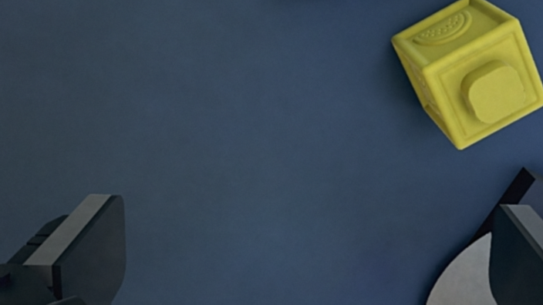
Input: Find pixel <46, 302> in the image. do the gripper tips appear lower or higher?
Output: higher
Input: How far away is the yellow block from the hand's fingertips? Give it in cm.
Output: 16.9
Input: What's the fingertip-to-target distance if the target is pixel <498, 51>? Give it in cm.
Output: 18.2
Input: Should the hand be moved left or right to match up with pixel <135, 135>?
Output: left
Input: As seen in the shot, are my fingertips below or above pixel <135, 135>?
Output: below
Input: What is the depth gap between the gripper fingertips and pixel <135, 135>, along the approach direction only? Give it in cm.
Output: 18.5
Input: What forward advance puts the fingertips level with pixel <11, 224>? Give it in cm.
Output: 18.1
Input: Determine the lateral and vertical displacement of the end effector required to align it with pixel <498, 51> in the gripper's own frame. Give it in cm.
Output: 9.1 to the right, then 2.1 up
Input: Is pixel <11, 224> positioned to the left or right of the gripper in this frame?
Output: left
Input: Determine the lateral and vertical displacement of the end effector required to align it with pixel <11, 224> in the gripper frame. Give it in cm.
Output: 16.5 to the left, then 8.0 down
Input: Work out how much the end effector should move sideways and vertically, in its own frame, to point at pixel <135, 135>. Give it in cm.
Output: 9.4 to the left, then 2.9 down
